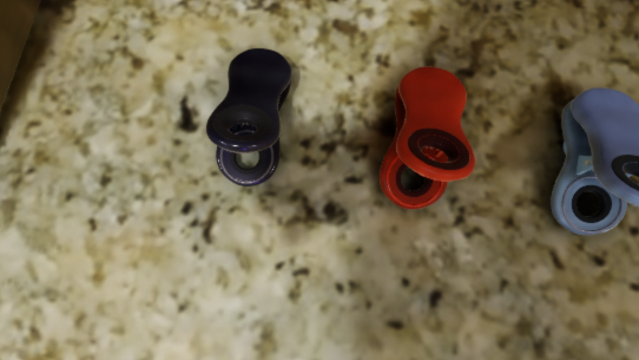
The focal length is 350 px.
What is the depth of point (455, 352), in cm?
16.7
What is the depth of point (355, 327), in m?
0.17
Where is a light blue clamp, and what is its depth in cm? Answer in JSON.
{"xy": [617, 120], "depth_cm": 16.4}
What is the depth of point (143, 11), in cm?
21.2
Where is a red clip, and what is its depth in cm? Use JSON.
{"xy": [422, 112], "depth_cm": 16.5}
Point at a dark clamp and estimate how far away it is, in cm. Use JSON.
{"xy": [258, 77], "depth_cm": 17.5}
